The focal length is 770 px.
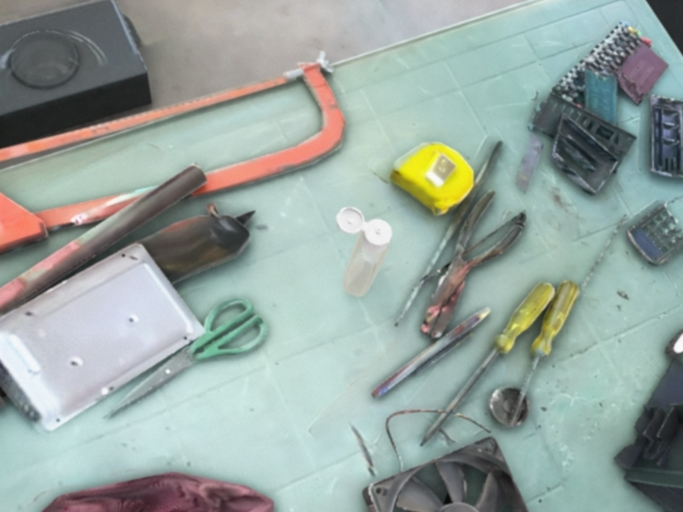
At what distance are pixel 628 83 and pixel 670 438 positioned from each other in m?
0.391

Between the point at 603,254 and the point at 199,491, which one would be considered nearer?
the point at 199,491

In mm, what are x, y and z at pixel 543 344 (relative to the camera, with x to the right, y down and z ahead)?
(188, 82, 720)

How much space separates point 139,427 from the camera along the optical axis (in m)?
0.665

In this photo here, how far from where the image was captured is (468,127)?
0.814 meters

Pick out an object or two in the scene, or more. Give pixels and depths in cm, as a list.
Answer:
- pipe (39, 272): 67.6 cm
- orange hacksaw (251, 170): 75.6 cm
- grey metal cover plate (122, 323): 67.4 cm
- pliers (449, 302): 73.3 cm
- black computer fan (509, 491): 66.6 cm

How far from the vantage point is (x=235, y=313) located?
2.336ft

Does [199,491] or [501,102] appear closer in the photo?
[199,491]

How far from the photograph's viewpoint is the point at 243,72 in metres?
1.649

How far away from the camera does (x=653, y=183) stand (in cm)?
81.8

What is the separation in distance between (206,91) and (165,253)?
982mm

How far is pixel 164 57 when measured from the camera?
163.5 centimetres

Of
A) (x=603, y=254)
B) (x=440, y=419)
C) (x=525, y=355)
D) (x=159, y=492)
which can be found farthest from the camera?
(x=603, y=254)

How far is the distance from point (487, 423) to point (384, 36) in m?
1.217

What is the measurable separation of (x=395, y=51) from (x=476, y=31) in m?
0.098

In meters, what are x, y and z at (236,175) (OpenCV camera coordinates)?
(-0.102, -0.078, 0.752)

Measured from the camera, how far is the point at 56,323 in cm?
66.0

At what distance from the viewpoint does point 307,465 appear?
0.673 m
